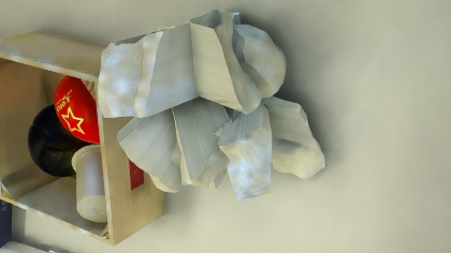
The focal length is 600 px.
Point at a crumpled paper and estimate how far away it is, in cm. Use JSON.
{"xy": [226, 102], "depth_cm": 33.4}
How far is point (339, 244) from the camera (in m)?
0.414
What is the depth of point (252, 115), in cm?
36.2
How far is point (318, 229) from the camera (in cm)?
41.9
